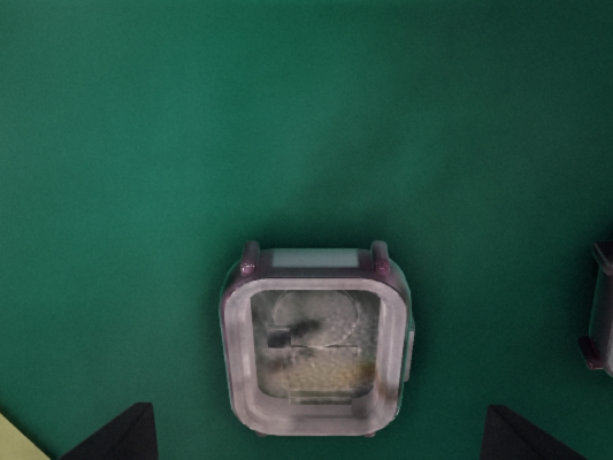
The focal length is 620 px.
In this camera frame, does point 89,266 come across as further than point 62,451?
No

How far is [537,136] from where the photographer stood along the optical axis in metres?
0.104

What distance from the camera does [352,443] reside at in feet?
0.499

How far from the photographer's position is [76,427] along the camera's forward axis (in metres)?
0.149

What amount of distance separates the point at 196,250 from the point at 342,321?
0.031 metres

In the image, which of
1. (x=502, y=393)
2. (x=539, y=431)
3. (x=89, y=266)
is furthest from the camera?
(x=502, y=393)

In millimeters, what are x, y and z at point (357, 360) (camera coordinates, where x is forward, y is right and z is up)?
(127, 10, -27)

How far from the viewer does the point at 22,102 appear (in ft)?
0.330

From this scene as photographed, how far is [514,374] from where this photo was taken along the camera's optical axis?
13.7 centimetres

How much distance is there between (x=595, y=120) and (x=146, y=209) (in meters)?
0.079

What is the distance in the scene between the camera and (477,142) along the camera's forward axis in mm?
104

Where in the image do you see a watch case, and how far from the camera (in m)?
[285, 313], 0.119 m

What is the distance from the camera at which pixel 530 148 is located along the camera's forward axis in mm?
105

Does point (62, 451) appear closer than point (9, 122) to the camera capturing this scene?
No

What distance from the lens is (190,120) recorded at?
0.102 metres

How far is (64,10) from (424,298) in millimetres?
83

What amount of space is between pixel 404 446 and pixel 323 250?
0.067 metres

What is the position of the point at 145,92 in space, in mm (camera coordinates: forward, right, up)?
(100, -26, 22)
